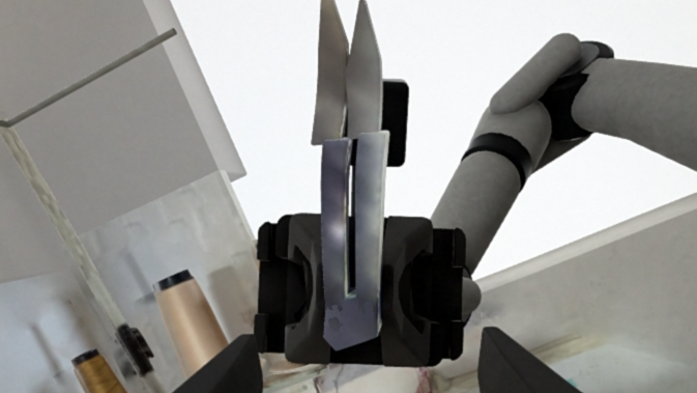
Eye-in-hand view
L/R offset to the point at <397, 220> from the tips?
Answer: Right 1.4 centimeters.
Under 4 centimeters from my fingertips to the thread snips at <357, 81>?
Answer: No.
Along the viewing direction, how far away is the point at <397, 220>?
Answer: 23.4 centimeters.
